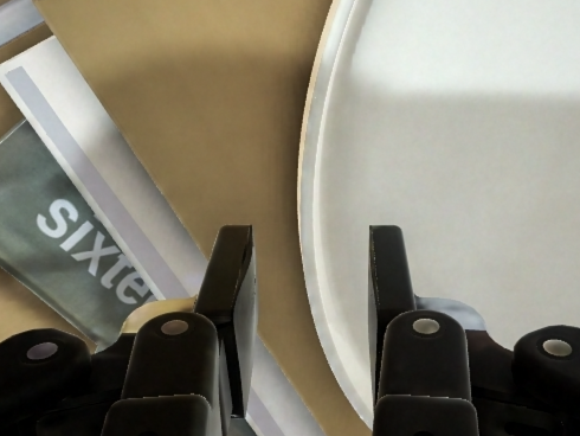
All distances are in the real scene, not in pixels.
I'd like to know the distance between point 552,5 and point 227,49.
approximately 8.9 cm
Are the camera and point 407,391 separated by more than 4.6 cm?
yes
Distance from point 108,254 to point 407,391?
approximately 14.2 cm
